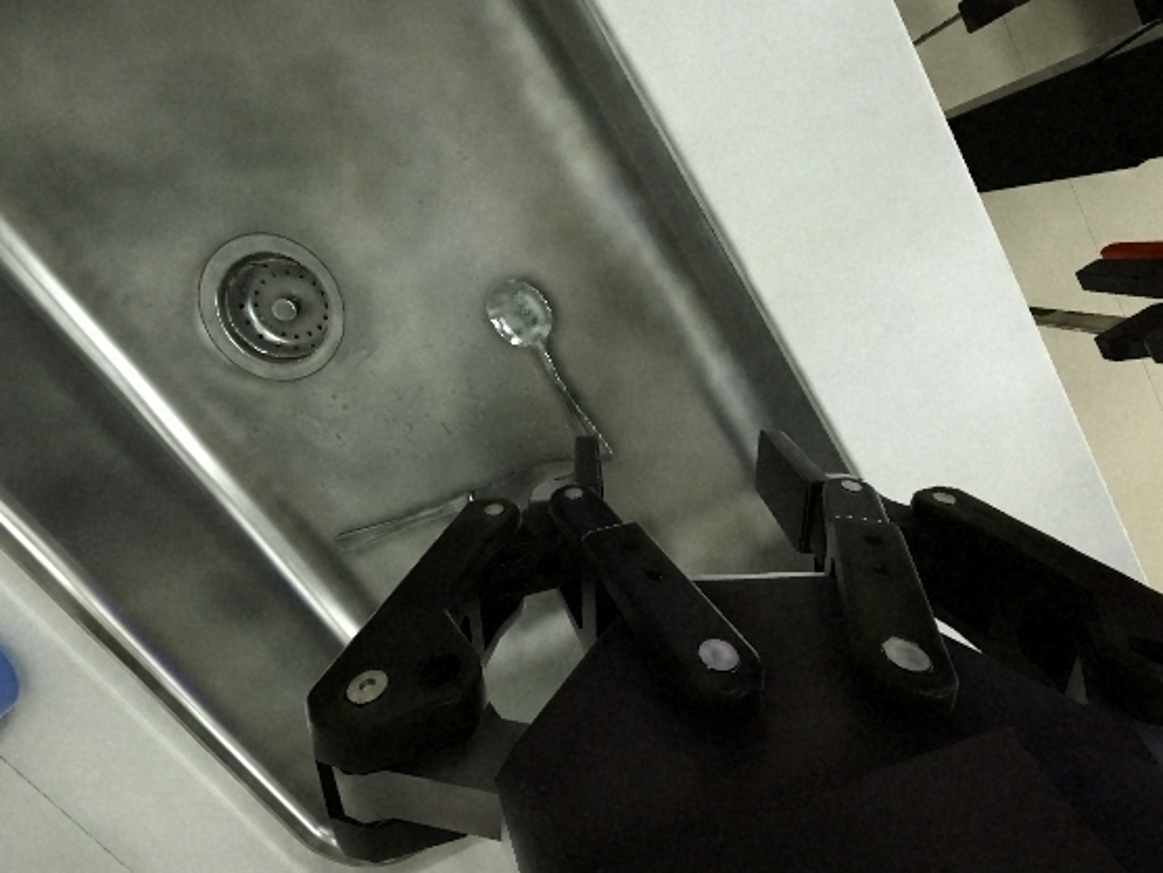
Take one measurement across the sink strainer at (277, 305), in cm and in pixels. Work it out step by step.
Physical span ≈ 7.7 cm
Edges: (277, 259), (277, 356)
Apparent span = 356 - 259 = 97 px
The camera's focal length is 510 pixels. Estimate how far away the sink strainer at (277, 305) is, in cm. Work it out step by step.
Depth = focal length · physical span / apparent span = 510 · 7.7 / 97 = 40.5 cm
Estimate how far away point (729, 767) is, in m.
0.061
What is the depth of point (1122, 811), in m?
0.033
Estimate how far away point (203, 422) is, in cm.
40.4
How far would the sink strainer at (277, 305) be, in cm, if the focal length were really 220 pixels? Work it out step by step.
Depth = focal length · physical span / apparent span = 220 · 7.7 / 97 = 17.5 cm
